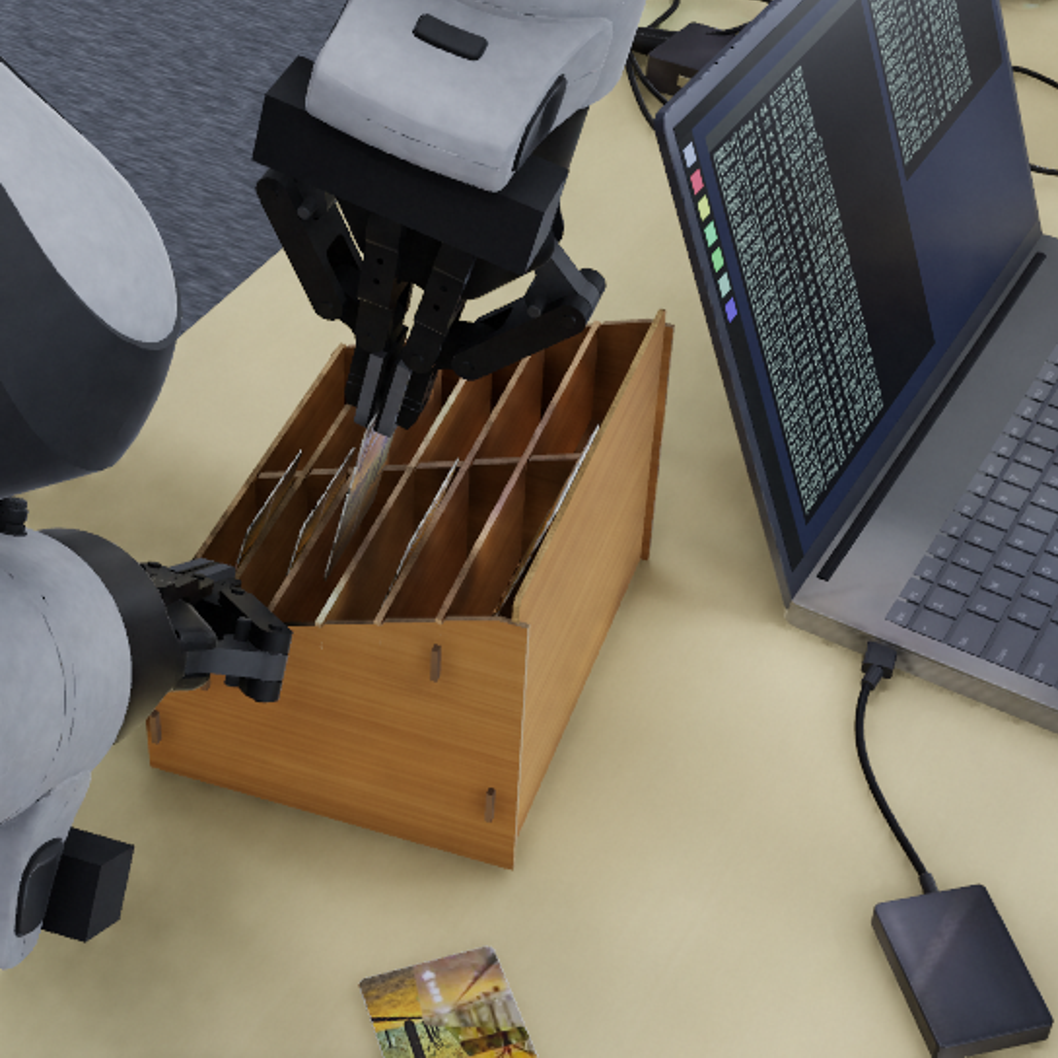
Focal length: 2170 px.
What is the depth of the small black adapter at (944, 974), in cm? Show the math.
Physical size ~ 5.0 cm
Edges: (902, 994), (1015, 942)
Apparent size = sqrt((1015 - 902)**2 + (994 - 942)**2) = 124 px
Depth = focal length * physical size / apparent size = 2170 * 5.0 / 124 = 87.5 cm
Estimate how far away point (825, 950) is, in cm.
85.1
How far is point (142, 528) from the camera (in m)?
1.009
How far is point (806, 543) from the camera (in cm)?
98.9
